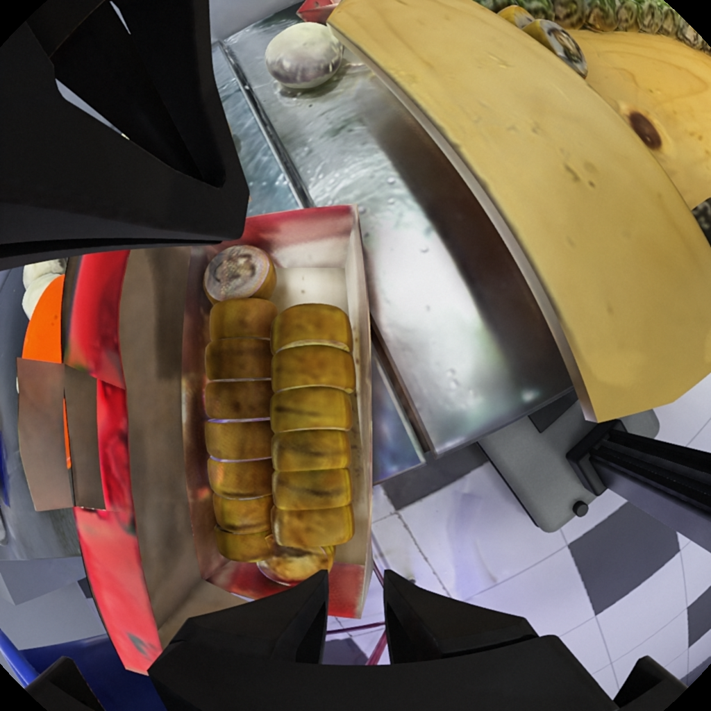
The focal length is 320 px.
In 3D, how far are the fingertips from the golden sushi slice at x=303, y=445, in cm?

6.9

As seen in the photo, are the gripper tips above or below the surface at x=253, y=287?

below

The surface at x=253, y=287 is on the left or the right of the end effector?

left

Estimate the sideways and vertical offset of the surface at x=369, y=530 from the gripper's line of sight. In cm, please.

0.7 right, 0.5 up

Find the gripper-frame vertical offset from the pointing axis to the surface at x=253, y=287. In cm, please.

13.3 up

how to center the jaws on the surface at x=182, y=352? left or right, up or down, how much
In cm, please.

9.8 left, 9.6 up

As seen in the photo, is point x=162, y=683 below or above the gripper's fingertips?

below

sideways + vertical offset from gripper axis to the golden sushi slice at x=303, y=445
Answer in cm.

2.6 left, 4.9 up

